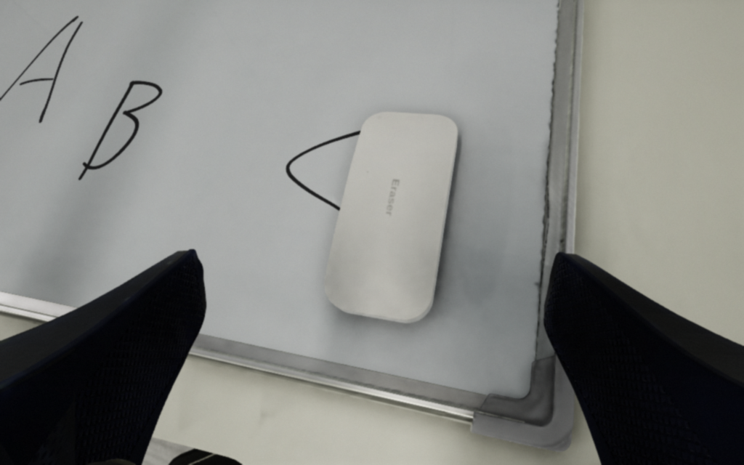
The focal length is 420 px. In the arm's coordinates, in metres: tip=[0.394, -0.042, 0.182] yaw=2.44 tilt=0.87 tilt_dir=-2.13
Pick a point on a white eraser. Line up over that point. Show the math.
White eraser: pixel (397, 176)
Going straight down, the gripper lands at: (409, 335)
Offset right in the image ≈ -0.004 m
Offset up in the image ≈ 0.086 m
Image right, in the arm's axes = (cos(yaw), sin(yaw)) = (cos(2.44), sin(2.44)) = (-0.764, 0.645)
Image up, in the arm's axes = (-sin(yaw), cos(yaw)) = (-0.645, -0.764)
Move = offset right × image right + offset up × image up = -0.004 × (-0.764, 0.645) + 0.086 × (-0.645, -0.764) = (-0.052, -0.068) m
New position = tip + move = (0.394, -0.042) + (-0.052, -0.068) = (0.342, -0.110) m
Distance to move = √((-0.052)² + (-0.068)²) = 0.086 m
Lined up to begin with (within 0.02 m)? 0.086 ≥ 0.02, so no
